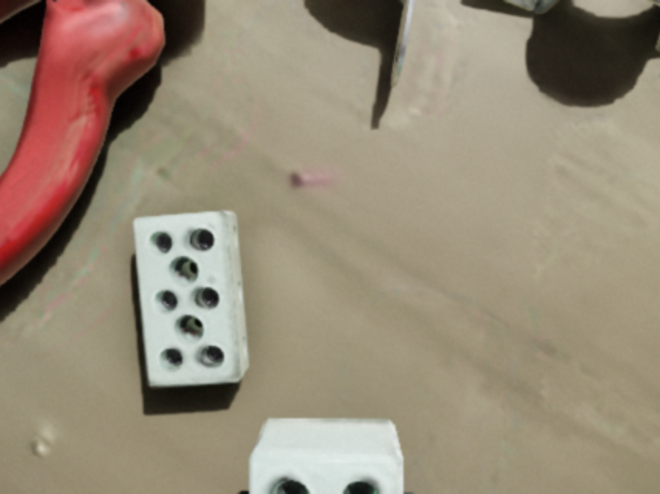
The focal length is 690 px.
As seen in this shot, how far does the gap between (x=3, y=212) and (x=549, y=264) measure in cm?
12.1

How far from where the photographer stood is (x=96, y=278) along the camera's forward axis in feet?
0.535

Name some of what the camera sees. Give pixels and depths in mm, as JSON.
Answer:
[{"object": "red pliers", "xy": [56, 118], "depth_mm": 141}, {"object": "white block", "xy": [224, 334], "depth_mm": 148}]

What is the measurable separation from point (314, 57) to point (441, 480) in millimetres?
104

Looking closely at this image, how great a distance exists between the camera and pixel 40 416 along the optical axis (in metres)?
0.165

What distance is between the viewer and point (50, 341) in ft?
0.537

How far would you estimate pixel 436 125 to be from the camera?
0.161 meters

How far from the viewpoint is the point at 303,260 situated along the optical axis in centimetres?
16.2

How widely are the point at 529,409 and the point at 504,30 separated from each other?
0.089m

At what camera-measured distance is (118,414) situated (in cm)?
16.4

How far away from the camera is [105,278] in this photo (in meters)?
0.163

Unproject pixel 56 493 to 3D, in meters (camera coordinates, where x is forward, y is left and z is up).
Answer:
(0.165, 0.066, -0.060)

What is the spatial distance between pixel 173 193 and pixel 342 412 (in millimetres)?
66

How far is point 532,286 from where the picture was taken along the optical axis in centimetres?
16.2

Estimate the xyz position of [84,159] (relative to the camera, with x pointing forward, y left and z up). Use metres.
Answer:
(0.146, 0.053, 0.019)
